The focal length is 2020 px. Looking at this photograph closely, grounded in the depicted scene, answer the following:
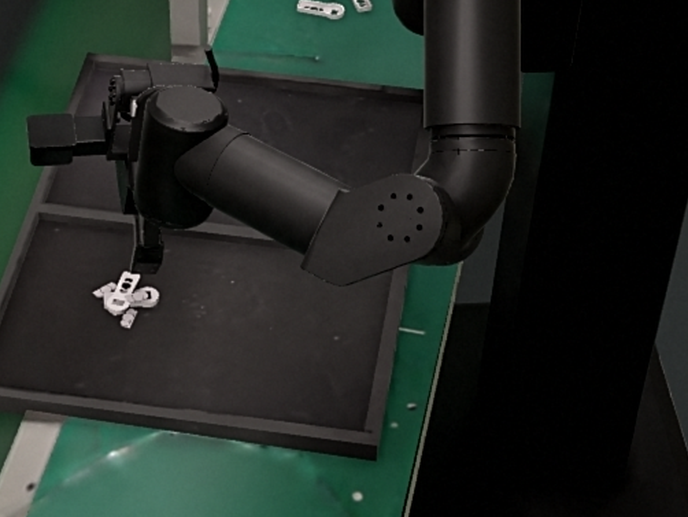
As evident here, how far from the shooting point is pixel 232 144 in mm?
1845

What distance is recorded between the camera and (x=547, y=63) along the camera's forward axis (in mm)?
2124

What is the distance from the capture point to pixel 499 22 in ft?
5.768

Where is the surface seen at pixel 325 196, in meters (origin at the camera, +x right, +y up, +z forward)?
(-0.017, 0.055, 1.807)

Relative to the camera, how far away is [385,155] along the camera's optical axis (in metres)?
2.314

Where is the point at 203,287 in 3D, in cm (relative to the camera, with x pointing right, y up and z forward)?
(-15.0, -3.1, 215.2)

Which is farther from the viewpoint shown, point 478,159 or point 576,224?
point 576,224

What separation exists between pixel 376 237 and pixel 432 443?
1002mm

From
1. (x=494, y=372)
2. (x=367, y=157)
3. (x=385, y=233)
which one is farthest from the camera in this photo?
(x=494, y=372)

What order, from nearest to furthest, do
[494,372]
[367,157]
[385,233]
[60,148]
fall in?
[385,233], [60,148], [367,157], [494,372]

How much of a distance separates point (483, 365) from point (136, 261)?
76.1 cm

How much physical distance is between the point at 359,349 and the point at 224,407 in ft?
0.530

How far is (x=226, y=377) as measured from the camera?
6.756ft

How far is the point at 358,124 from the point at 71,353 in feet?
1.569

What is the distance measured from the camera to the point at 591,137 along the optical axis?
7.321 ft

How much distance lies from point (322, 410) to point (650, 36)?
528 mm

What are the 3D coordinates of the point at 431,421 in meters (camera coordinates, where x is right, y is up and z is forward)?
(0.117, -0.220, 2.730)

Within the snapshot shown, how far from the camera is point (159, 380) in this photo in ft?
6.737

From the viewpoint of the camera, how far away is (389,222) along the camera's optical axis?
1736mm

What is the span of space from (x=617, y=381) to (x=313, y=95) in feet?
1.733

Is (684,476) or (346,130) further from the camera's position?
(684,476)

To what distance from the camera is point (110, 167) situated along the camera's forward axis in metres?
2.285

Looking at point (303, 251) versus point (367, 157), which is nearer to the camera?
point (303, 251)
